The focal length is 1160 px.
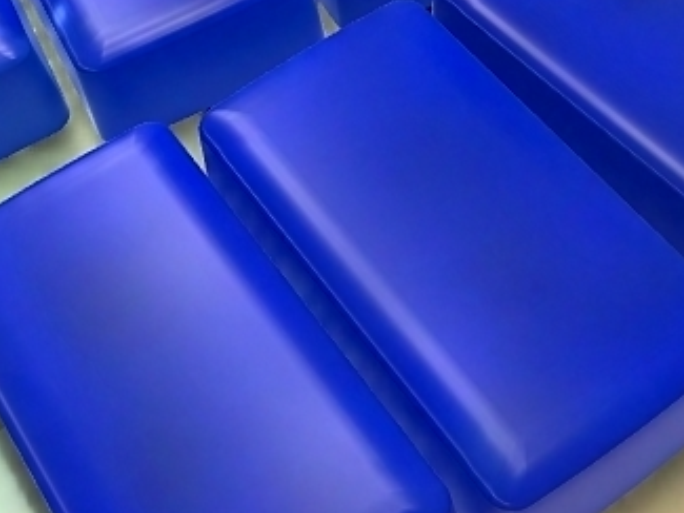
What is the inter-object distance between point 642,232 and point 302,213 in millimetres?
83

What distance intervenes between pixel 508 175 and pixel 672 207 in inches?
1.64

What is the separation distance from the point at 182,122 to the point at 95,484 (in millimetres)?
129

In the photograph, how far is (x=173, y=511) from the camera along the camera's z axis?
0.840ft

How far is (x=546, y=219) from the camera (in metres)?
0.283

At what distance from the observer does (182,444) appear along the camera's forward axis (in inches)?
10.38

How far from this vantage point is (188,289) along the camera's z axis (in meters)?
0.283

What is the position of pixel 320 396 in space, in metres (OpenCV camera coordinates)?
(-0.005, 0.031, 0.266)

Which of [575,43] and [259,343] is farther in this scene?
[575,43]

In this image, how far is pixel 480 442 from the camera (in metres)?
0.257

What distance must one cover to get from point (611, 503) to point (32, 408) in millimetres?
138

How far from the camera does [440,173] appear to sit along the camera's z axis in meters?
0.292

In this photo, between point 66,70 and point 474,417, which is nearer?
point 474,417

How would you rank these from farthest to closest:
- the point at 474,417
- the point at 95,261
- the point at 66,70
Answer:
the point at 66,70, the point at 95,261, the point at 474,417

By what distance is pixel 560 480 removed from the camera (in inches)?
9.99

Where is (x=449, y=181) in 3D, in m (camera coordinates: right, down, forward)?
(0.027, -0.019, 0.291)

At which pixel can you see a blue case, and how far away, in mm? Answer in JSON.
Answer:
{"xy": [161, 408], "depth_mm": 268}

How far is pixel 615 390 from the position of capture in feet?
0.852
